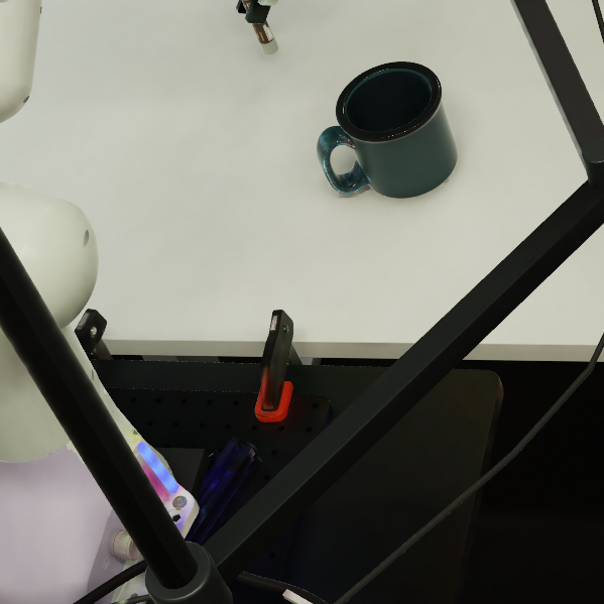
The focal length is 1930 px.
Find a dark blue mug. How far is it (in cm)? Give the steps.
Location: (397, 136)
Endpoints: (316, 151), (447, 117)
Span in the image = √((447 - 316)² + (151 - 117)²) = 135 px
Real span ≈ 12.8 cm
Distance = focal length × real span / span in the image = 1930 × 12.8 / 135 = 183.0 cm
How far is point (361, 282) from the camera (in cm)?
181.3
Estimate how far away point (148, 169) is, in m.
2.018
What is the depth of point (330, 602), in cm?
156.6
